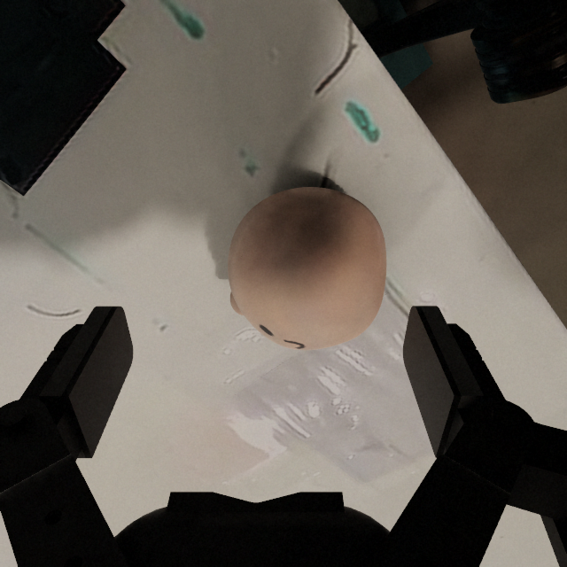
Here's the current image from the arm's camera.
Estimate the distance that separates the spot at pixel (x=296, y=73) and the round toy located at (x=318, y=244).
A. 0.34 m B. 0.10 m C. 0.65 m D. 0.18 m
B
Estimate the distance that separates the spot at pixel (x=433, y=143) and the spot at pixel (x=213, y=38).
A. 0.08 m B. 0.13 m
B
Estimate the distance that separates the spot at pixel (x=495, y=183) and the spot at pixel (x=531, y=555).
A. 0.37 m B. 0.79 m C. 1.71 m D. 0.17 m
B
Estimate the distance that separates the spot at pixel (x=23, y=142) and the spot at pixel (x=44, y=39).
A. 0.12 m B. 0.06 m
B
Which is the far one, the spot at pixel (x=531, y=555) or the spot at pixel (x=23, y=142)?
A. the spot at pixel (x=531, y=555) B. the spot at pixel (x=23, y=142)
A
